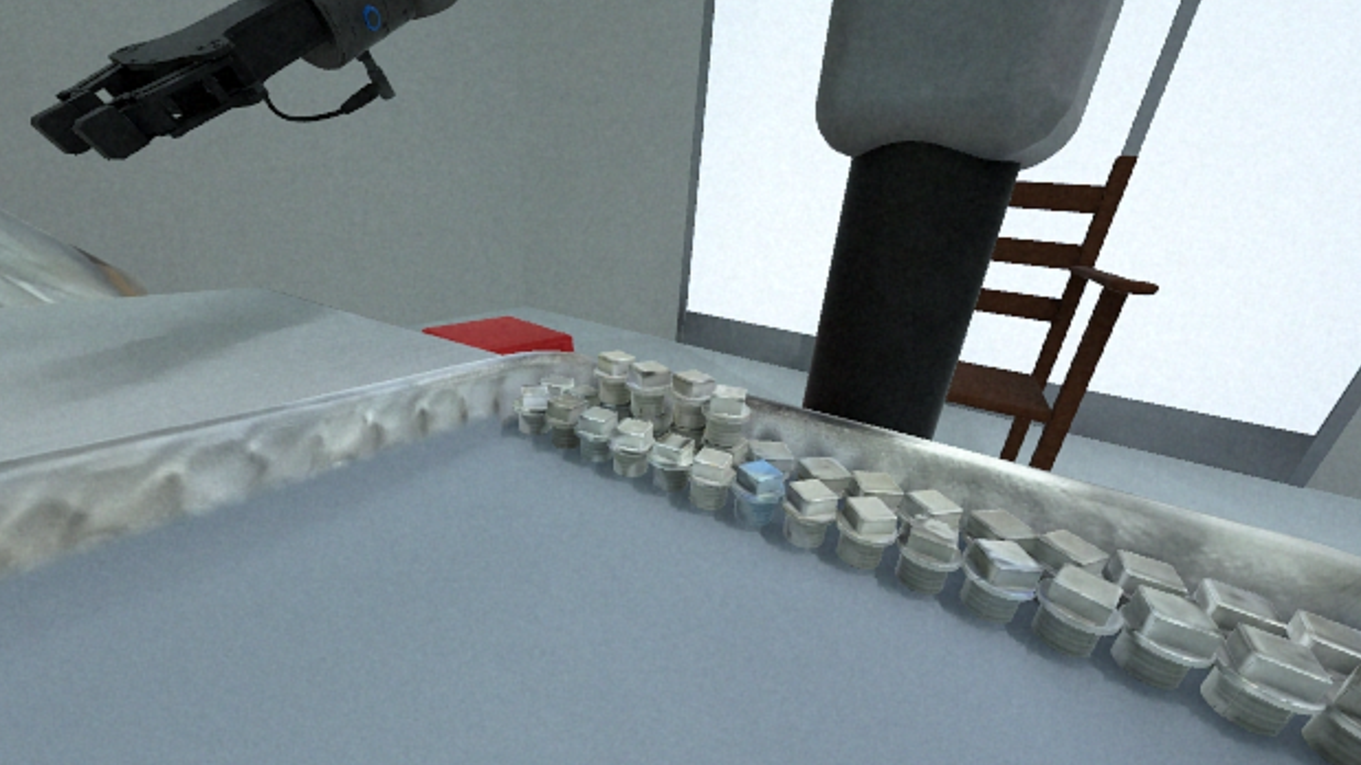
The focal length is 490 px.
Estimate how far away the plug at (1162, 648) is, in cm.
17.2
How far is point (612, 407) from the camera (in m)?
0.298
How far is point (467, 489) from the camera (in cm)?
25.4
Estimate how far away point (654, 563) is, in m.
0.212
